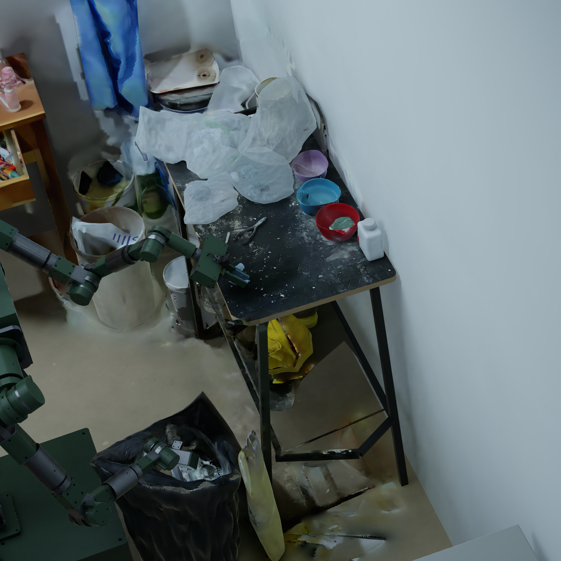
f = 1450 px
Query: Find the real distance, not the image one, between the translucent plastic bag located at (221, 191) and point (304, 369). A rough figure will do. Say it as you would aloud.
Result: two feet
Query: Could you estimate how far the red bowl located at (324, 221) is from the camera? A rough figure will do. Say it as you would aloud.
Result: fourteen feet
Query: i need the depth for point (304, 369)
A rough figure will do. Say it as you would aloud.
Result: sixteen feet
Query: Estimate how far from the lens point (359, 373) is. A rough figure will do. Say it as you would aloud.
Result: seventeen feet
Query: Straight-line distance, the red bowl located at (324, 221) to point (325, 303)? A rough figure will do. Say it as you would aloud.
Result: two feet
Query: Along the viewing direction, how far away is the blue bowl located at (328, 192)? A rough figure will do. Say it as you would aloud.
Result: fifteen feet
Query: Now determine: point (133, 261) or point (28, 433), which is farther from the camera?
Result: point (28, 433)
